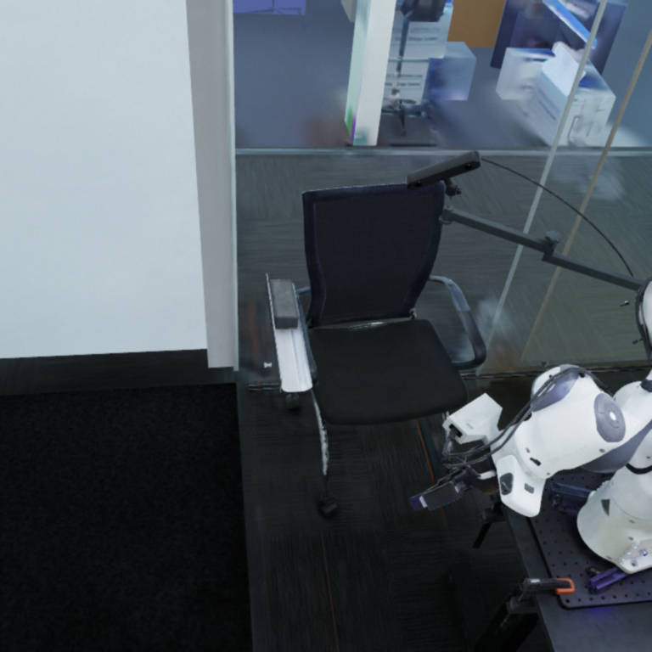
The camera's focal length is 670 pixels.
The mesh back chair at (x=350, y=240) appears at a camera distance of 2.1 metres.
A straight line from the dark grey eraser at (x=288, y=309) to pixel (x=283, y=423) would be 1.3 metres long.
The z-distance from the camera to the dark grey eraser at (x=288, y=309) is 1.3 metres.
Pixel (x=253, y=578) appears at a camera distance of 2.1 metres.
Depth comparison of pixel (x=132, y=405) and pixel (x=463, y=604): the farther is pixel (x=132, y=405).
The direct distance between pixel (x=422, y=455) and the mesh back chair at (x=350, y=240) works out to 0.9 metres.
